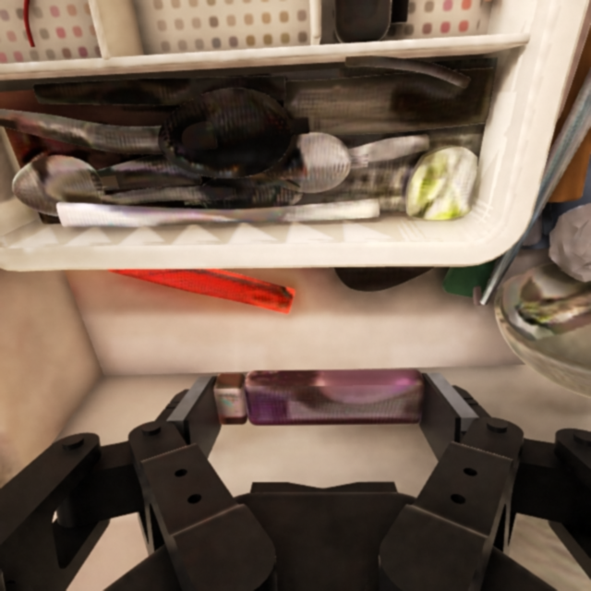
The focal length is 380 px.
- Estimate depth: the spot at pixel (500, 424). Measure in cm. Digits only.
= 9.7
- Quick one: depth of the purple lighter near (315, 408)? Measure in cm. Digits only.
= 13.9
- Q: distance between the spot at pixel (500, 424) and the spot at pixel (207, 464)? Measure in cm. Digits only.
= 7.3
